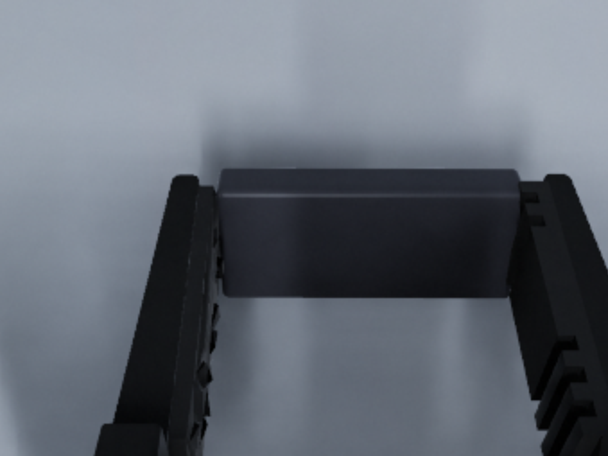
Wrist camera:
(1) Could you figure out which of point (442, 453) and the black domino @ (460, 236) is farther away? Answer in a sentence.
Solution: Point (442, 453) lies farther out.
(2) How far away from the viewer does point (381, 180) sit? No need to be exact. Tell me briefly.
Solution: Roughly 11 centimetres from the viewpoint.
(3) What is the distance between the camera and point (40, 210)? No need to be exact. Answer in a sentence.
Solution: Its depth is about 15 centimetres.
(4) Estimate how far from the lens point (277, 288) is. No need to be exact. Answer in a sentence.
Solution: It's roughly 12 centimetres from the lens.
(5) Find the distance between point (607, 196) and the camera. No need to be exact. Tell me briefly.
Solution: Around 15 centimetres.
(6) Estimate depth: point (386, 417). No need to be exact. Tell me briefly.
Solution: Approximately 19 centimetres.
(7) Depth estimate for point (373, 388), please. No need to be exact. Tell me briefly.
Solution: Approximately 18 centimetres.
